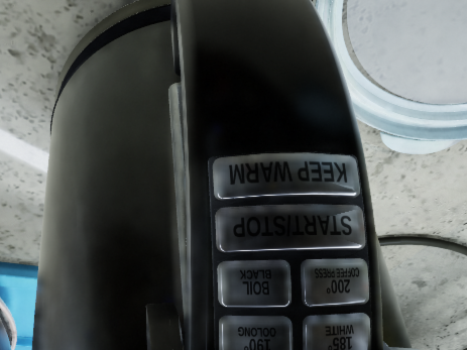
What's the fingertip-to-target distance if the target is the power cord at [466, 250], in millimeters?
349 millimeters
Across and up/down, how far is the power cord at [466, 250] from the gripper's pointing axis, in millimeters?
right: 218 millimeters; down: 61 millimeters
